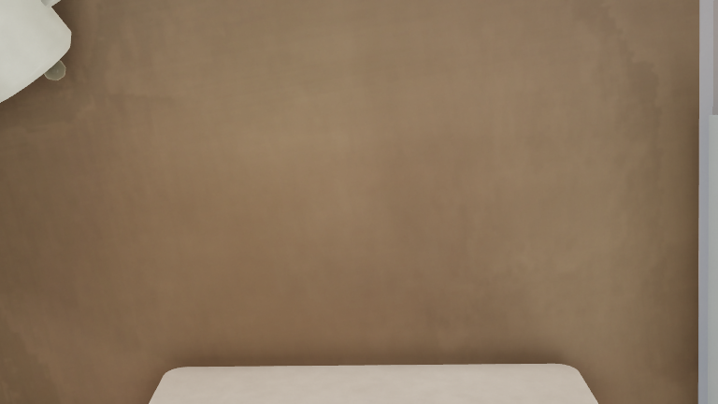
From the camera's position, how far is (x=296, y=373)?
0.14 m

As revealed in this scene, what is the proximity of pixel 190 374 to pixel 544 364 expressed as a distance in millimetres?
62

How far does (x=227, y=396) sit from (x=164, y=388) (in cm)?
1.2

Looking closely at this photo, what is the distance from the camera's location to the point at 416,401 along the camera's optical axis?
0.13 metres

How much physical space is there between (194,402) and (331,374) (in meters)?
0.02

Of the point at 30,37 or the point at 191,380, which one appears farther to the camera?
the point at 191,380

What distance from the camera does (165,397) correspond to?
0.14 meters

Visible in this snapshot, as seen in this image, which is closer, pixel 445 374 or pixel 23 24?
pixel 23 24

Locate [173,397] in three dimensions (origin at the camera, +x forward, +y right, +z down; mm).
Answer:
(136, -30, 32)

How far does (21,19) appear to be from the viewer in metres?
0.12

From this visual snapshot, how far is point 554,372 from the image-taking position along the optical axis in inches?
5.66

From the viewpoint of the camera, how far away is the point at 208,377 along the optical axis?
143 millimetres

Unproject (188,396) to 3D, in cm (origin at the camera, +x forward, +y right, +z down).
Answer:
(13.6, -2.8, 3.2)

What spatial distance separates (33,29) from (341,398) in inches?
2.91

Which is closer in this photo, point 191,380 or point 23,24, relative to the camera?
point 23,24

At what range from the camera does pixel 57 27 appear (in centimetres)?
12.5

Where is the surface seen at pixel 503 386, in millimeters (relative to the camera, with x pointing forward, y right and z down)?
(139, 24, 31)

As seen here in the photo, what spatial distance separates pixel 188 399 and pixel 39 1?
66mm

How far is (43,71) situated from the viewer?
0.12 meters

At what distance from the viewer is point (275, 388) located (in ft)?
0.46
